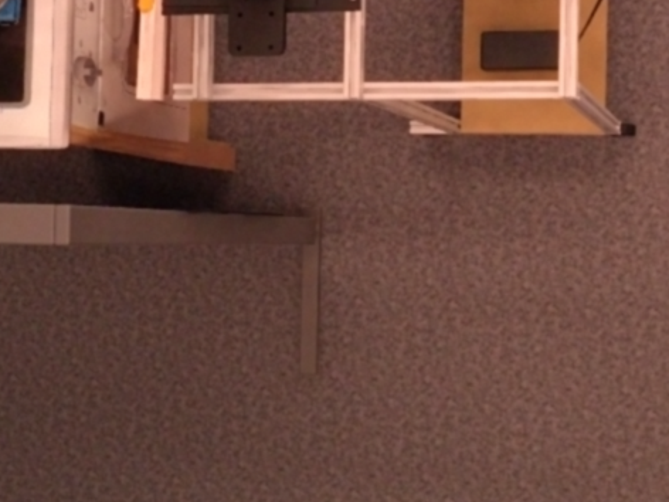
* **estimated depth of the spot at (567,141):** 2.20 m.
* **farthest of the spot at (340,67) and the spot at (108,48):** The spot at (340,67).
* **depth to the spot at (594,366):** 2.19 m.
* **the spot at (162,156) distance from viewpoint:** 2.07 m.
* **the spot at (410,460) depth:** 2.28 m.
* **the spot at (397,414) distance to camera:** 2.28 m.
